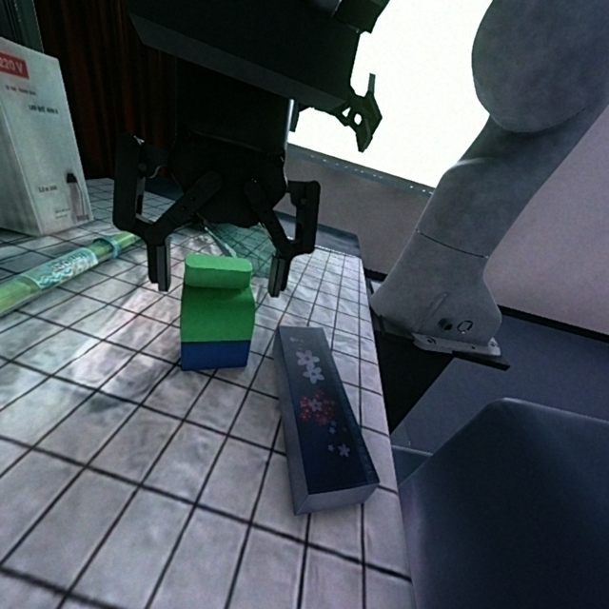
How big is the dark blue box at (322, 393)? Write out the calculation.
Actual size ≈ 15.8 cm
Opposite edges: (314, 327), (338, 508)
Size in pixels = sqrt((338 - 314)^2 + (508 - 327)^2) = 183 px
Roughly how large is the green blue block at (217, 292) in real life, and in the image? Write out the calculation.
Actual size ≈ 8.0 cm
Opposite edges: (217, 256), (217, 340)
Size in pixels = 340 - 256 = 84 px
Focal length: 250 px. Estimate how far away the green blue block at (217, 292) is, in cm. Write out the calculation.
Distance from the camera = focal length * actual size / size in pixels = 250 * 8.0 / 84 = 23.8 cm
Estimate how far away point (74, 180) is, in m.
0.389
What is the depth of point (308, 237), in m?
0.214
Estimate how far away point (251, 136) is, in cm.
14.9
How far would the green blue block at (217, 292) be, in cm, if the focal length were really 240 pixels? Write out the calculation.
Distance from the camera = focal length * actual size / size in pixels = 240 * 8.0 / 84 = 22.9 cm
